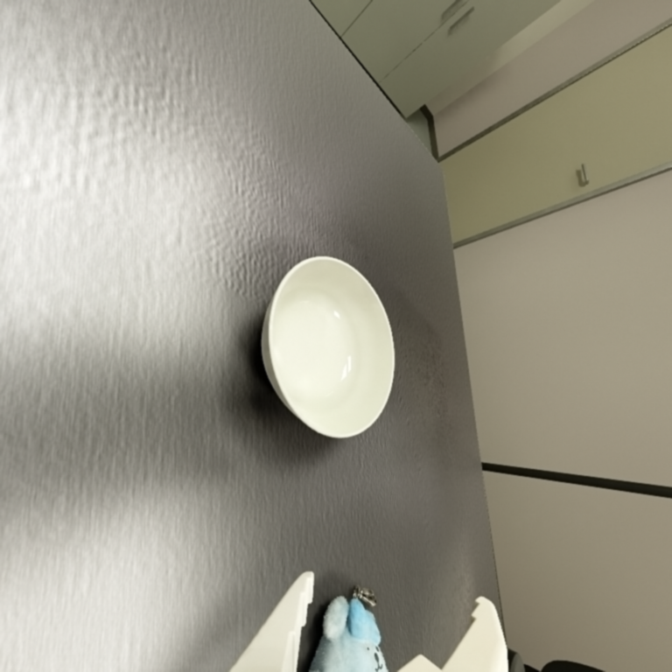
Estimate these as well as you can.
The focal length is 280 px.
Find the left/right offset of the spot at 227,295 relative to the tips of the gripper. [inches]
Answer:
My estimate is 3.4 inches to the left.
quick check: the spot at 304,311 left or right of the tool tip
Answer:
Looks like left.
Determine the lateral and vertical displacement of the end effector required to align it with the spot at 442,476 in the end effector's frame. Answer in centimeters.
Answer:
The gripper should go 14.7 centimeters to the right and 5.7 centimeters down.
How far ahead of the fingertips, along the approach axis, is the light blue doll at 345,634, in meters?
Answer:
Looks like 0.065 meters.
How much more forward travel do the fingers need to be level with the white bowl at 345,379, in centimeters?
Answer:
11.4 centimeters in the pointing direction.
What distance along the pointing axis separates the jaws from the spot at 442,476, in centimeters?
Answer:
It's 26.6 centimeters.
